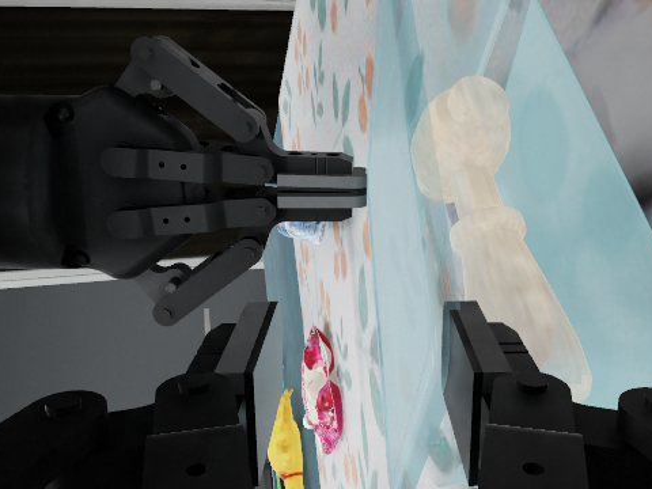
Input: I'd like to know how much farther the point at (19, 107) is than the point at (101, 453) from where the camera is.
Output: Close to 0.187 m.
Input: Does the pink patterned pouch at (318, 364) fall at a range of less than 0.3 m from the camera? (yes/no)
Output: no
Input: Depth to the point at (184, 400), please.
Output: Roughly 0.110 m.
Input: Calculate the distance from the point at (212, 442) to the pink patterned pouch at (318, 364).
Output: Around 0.507 m, point to point.
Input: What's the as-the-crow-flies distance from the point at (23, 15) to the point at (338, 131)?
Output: Around 1.000 m, point to point.
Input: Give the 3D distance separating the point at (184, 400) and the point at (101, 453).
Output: They're about 0.014 m apart.
